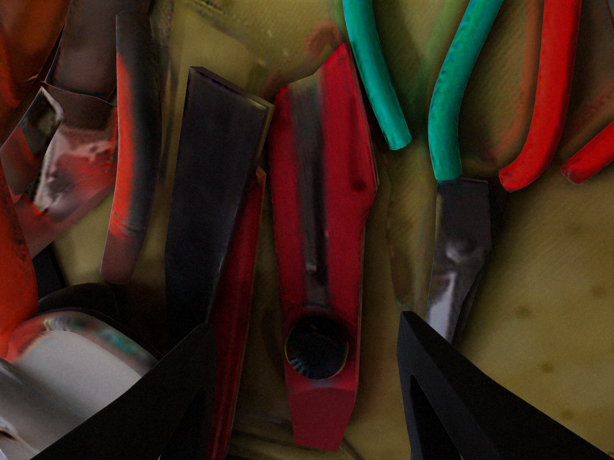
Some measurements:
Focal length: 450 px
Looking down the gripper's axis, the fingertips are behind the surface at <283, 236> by 6 cm.
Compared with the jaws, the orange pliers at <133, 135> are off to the left.
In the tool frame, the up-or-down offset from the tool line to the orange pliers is 3 cm up.
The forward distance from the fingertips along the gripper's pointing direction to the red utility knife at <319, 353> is 4 cm.
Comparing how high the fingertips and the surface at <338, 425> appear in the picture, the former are higher.
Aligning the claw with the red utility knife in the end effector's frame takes 0 cm to the right and 4 cm down.
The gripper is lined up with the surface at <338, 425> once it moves 1 cm to the right and 9 cm down.
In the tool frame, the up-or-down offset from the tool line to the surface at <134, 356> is 2 cm down.
